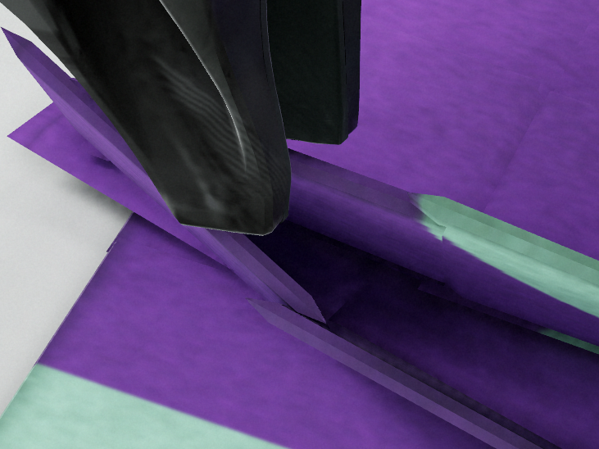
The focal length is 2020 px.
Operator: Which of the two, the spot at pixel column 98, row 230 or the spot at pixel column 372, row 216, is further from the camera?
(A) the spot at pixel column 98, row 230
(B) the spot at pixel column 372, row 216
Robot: (A)
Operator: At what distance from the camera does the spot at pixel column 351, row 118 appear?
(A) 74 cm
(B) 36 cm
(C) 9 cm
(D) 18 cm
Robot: (B)
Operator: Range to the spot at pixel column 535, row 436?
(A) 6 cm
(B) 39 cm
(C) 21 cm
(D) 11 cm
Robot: (B)
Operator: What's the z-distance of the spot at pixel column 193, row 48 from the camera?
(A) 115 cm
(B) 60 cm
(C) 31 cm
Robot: (C)
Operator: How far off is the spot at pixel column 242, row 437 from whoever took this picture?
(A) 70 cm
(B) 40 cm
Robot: (B)
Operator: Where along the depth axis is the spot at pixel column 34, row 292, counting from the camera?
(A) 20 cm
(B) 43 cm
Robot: (B)
